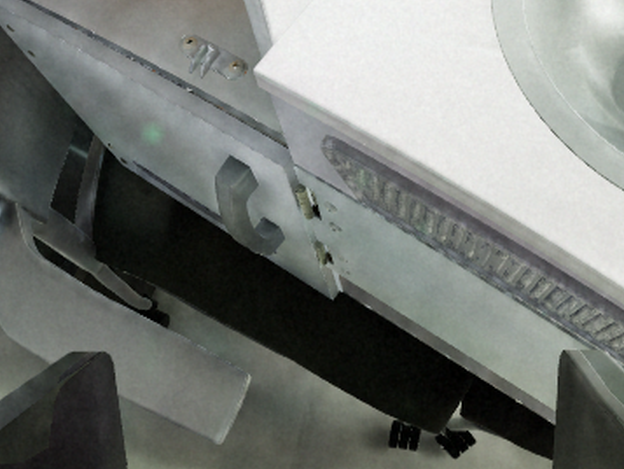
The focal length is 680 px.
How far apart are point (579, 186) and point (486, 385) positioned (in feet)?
1.520

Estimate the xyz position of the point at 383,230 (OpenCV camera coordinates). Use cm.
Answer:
(3.4, -0.2, 31.8)

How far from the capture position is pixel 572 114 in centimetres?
20.9

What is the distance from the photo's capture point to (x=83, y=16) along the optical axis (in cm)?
35.5

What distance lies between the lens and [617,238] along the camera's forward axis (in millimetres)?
195

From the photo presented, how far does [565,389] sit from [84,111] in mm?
496

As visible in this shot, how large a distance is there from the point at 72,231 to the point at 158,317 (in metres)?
0.481

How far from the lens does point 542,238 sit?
0.199 metres

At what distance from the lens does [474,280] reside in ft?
0.977

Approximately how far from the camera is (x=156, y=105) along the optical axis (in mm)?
357

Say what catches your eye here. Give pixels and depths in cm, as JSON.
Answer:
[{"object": "cabinet door", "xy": [203, 170], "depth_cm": 43.4}]

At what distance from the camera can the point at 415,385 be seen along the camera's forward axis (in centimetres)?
61.0

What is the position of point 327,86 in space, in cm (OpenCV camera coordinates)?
(0.5, -4.9, 22.2)

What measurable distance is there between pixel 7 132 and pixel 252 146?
26.7cm

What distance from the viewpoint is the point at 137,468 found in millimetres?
1049
